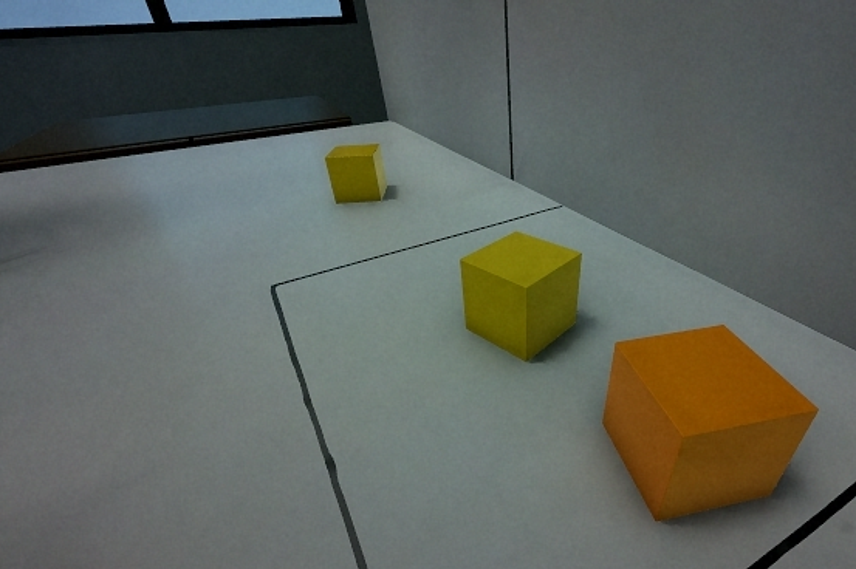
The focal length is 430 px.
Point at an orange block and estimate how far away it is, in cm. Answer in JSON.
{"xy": [689, 432], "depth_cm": 11.0}
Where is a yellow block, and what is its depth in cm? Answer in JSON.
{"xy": [359, 173], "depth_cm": 36.5}
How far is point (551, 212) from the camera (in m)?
0.342
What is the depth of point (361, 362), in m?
0.199
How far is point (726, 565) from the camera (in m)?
0.120
